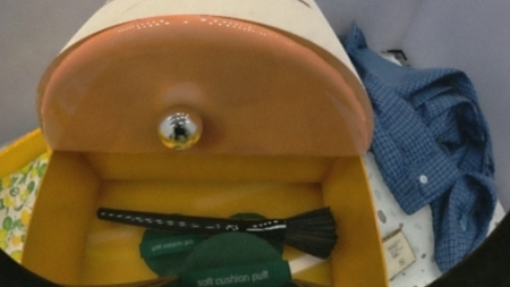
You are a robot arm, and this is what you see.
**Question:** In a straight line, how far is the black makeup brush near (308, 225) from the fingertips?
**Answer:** 3.4 inches

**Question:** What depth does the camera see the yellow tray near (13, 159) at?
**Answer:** 11.1 inches

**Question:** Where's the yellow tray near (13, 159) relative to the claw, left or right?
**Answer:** Left

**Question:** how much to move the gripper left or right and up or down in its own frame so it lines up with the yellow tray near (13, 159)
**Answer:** Left: 13.7 inches and down: 0.7 inches

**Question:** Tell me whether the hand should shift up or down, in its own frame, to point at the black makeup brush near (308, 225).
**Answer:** Down

